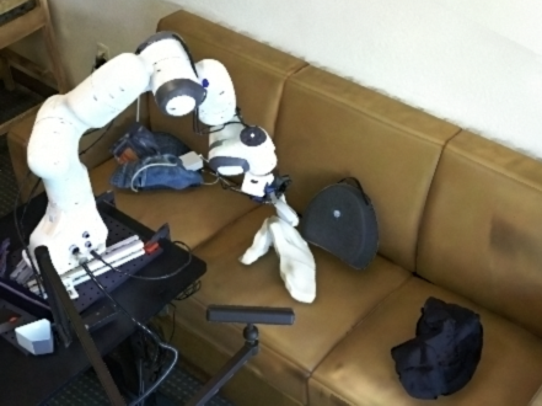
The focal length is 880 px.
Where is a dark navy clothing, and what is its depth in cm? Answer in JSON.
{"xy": [451, 337], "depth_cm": 232.4}
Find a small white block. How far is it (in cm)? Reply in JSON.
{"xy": [32, 334], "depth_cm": 208.9}
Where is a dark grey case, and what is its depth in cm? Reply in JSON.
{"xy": [339, 224], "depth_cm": 268.5}
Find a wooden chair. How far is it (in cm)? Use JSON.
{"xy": [38, 10], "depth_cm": 369.9}
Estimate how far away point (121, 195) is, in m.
2.98
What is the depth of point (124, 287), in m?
2.29
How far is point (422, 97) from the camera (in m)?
2.69
